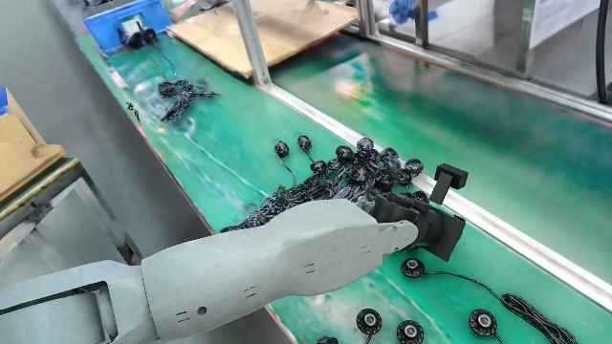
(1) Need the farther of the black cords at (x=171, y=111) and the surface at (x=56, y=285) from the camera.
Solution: The black cords at (x=171, y=111)
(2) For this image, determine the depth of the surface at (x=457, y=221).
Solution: 65.3cm
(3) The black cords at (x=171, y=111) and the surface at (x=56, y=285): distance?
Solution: 100.5cm
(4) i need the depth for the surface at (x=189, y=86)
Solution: 149.3cm
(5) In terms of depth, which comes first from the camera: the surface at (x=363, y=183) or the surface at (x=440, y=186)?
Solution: The surface at (x=440, y=186)
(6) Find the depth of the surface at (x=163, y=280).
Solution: 46.0cm
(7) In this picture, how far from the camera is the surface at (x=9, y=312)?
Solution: 41.3cm
